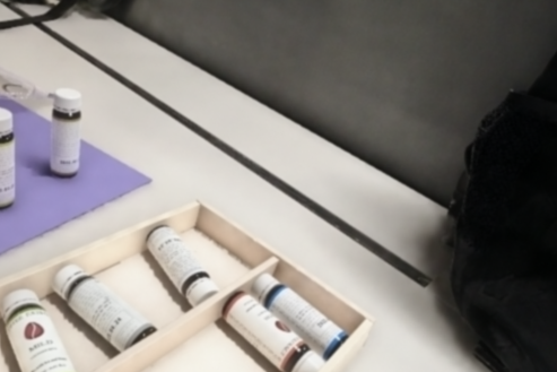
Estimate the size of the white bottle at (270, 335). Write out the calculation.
Physical span ≈ 6.3 cm
Opposite edges: (229, 298), (298, 361)
Apparent span = √((298 - 229)² + (361 - 298)²) = 93 px
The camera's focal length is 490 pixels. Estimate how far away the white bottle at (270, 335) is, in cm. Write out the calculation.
Depth = focal length × physical span / apparent span = 490 × 6.3 / 93 = 33.2 cm
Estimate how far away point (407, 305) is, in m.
0.42
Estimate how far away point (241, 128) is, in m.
0.64
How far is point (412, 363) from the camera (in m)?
0.36
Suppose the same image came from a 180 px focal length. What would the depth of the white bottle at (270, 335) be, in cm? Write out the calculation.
Depth = focal length × physical span / apparent span = 180 × 6.3 / 93 = 12.2 cm
